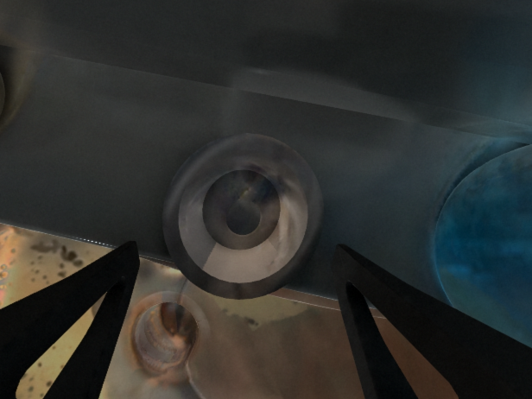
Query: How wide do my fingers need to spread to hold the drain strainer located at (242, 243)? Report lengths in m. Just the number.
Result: 0.065
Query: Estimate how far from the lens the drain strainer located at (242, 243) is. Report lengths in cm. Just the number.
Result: 12.9
